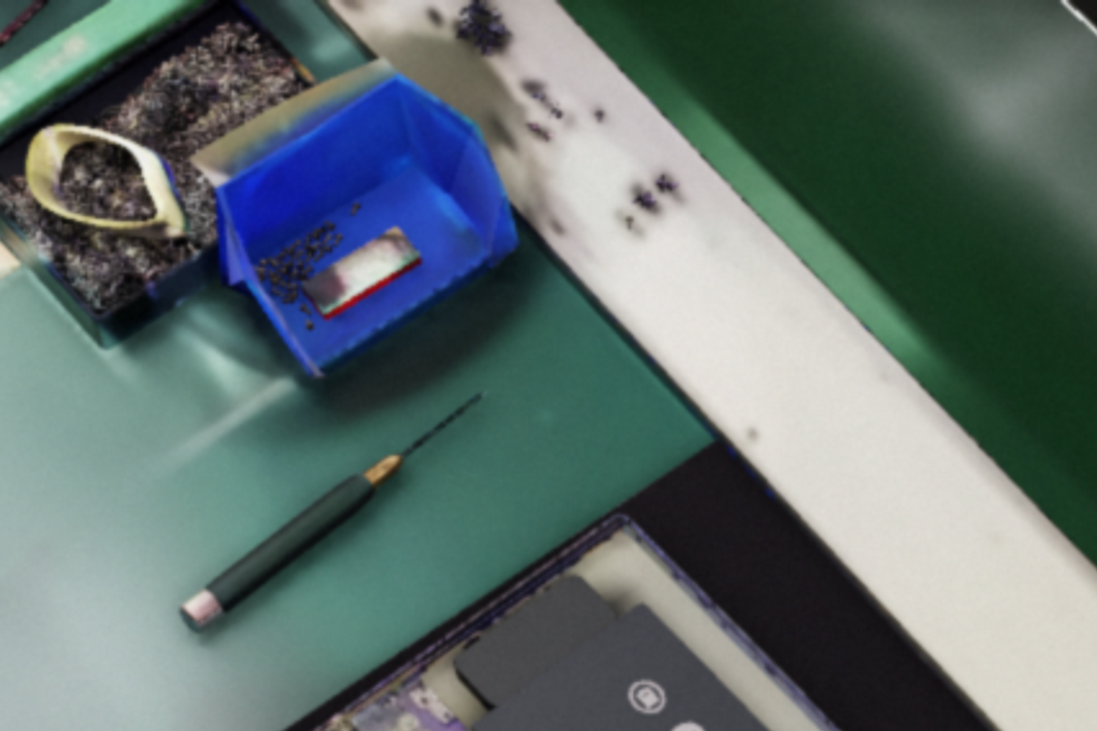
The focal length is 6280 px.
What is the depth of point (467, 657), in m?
2.413
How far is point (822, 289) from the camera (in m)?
2.504
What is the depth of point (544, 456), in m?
2.486
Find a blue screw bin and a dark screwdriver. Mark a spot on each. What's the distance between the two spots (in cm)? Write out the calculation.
Blue screw bin: pixel (330, 132), depth ~ 252.6 cm
Dark screwdriver: pixel (230, 582), depth ~ 245.2 cm
Offset in the image plane ~ 18.4 cm
Depth offset = 252.6 - 245.2 = 7.4 cm
Straight-line distance = sqrt(offset in the image plane**2 + depth offset**2) = sqrt(18.4**2 + 7.4**2) = 19.8 cm
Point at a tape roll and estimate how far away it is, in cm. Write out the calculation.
Position in the image: (163, 227)
Opposite edges: (28, 156), (185, 208)
Size in pixels = sqrt((185 - 28)**2 + (208 - 156)**2) = 165 px
Actual size ~ 6.8 cm
Distance from the camera = focal length * actual size / size in pixels = 6280 * 6.8 / 165 = 258.8 cm
